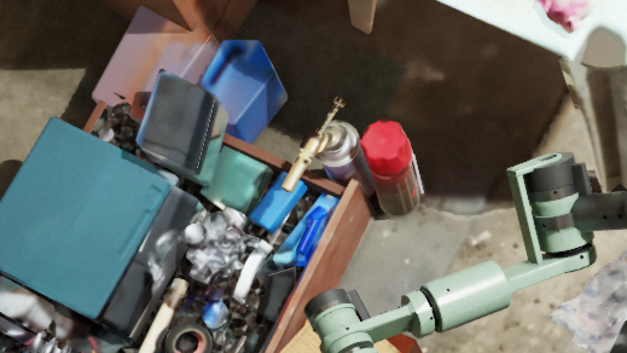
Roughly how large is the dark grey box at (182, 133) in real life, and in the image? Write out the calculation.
Actual size: about 13.2 cm
Edge pixels: (170, 170), (199, 87)
Size in the image = sqrt((199 - 170)^2 + (170 - 87)^2) = 88 px
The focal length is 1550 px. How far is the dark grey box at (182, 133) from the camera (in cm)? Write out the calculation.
Depth = focal length * actual size / size in the image = 1550 * 13.2 / 88 = 232.5 cm
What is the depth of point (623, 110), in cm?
212.9
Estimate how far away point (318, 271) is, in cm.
226.0
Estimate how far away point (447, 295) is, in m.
1.824
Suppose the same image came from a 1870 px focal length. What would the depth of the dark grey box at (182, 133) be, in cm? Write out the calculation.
Depth = focal length * actual size / size in the image = 1870 * 13.2 / 88 = 280.5 cm
